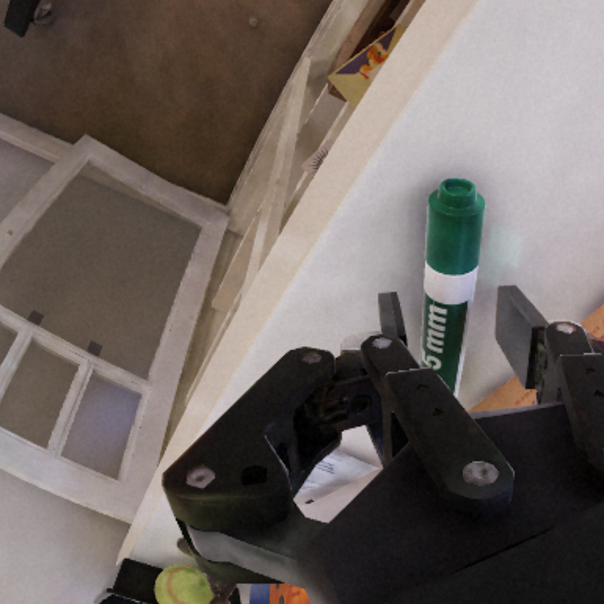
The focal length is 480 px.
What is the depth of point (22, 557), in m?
0.518
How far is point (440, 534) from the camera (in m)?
0.065
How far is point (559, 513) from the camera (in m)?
0.066
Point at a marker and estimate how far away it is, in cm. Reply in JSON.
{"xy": [441, 314], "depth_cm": 16.4}
